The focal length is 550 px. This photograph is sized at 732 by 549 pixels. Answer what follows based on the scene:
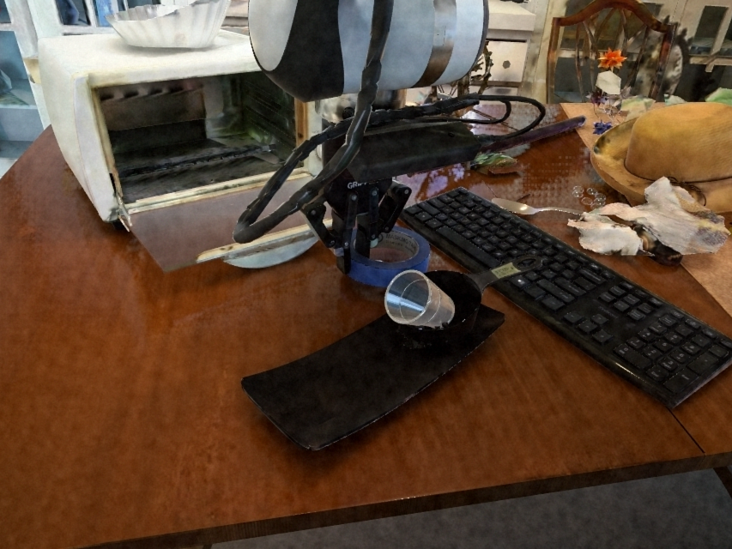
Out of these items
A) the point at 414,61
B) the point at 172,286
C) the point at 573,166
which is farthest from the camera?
the point at 573,166

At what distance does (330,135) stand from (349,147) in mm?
124

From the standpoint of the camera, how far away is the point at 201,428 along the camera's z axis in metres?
0.470

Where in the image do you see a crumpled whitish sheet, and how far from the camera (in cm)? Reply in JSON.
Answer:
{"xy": [675, 211], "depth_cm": 76.9}

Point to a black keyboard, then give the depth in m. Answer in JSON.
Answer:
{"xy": [662, 346], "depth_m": 0.551}

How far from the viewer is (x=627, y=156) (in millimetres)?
923

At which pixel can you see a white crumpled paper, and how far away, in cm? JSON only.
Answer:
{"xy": [597, 234], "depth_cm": 73.8}

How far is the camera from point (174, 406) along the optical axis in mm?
490

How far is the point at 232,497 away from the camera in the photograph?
417 millimetres

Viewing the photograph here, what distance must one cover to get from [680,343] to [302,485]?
0.408m

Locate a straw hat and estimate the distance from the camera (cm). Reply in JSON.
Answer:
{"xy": [698, 155], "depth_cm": 80.5}

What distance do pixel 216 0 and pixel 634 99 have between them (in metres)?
0.865

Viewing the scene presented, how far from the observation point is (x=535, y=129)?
1062mm

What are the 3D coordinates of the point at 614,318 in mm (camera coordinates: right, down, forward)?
(274, 49, 591)

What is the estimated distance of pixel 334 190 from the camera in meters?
0.561

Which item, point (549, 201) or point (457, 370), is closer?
point (457, 370)

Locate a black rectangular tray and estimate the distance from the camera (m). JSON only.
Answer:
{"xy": [315, 405], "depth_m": 0.473}

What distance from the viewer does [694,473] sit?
1.347 m

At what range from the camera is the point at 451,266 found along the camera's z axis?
2.286 ft

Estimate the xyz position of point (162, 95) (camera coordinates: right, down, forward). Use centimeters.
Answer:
(-32.5, -28.6, 88.9)

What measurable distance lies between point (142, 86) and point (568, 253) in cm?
68.6

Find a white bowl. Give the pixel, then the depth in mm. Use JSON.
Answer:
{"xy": [196, 22], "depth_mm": 719}

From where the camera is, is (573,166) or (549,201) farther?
(573,166)
